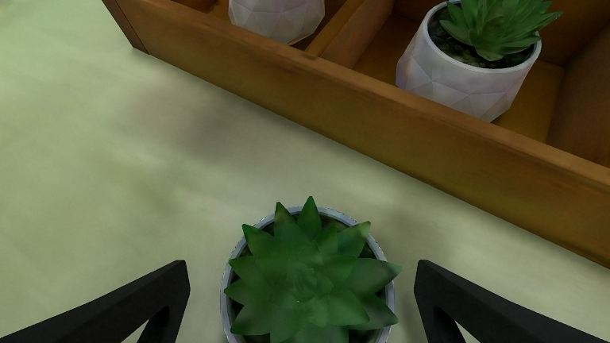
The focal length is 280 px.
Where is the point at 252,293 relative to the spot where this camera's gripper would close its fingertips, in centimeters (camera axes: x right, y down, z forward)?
(-1.5, 0.1, -1.3)

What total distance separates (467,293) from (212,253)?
110 mm

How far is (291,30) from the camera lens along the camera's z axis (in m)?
0.179

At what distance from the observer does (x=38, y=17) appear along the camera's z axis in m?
0.226

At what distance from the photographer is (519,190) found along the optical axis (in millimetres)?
121

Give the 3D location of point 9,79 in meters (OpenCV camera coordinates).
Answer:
(-0.203, -0.063, 0.195)

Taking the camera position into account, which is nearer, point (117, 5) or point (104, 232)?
point (104, 232)

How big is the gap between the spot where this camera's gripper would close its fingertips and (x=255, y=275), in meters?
0.021

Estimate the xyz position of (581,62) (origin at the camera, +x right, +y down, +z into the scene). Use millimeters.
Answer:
(161, -64, 165)

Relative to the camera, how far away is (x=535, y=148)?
105mm

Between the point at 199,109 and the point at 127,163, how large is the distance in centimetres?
5.2

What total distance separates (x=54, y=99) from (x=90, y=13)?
91mm

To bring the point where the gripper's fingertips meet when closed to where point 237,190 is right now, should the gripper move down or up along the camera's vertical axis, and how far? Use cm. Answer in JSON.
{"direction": "up", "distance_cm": 2.6}

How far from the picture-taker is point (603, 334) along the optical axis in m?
0.119

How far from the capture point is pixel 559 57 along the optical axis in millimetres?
181

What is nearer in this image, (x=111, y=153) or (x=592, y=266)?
(x=592, y=266)

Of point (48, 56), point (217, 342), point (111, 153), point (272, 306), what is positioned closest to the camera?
point (272, 306)

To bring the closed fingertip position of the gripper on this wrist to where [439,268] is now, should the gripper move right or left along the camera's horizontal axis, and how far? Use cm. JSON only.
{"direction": "right", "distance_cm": 4.2}

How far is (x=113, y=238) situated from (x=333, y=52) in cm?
14.6

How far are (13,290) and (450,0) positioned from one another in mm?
259

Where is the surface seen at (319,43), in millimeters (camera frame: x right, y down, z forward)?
(7, -61, 136)

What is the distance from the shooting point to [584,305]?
12.4cm

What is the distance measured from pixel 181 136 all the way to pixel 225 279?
4.26 inches

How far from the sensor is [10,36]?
8.51 inches

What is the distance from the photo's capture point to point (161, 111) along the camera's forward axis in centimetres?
17.9

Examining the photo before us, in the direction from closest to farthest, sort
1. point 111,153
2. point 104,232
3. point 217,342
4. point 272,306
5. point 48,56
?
point 272,306 → point 217,342 → point 104,232 → point 111,153 → point 48,56
